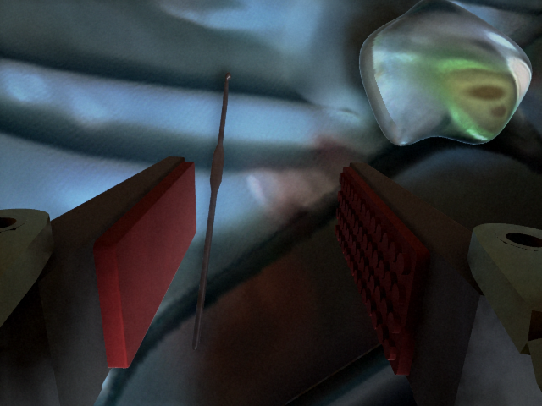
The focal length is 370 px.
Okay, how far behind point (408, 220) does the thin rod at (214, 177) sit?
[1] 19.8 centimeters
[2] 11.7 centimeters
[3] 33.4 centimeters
2
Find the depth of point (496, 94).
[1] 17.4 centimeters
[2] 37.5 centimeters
1
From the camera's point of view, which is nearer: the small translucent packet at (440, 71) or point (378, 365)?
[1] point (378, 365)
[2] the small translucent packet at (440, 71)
1
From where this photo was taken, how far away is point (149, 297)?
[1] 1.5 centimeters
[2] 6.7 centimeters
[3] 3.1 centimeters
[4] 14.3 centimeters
2
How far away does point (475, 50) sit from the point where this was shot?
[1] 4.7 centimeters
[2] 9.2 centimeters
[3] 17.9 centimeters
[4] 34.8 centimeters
3
